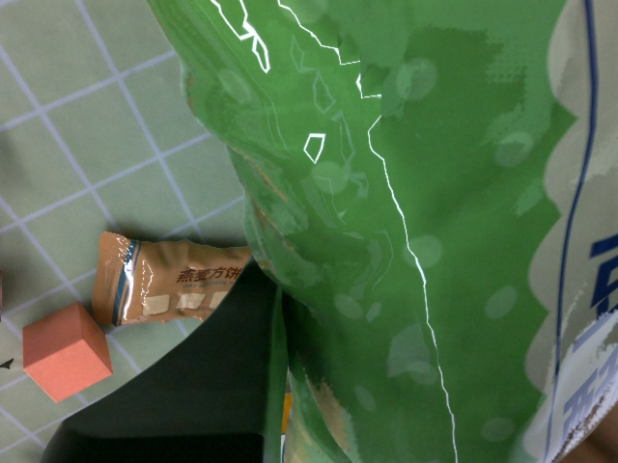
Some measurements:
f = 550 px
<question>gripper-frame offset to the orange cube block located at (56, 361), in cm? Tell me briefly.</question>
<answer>17.4 cm left, 14.2 cm down and 12.6 cm forward, gripper frame.</answer>
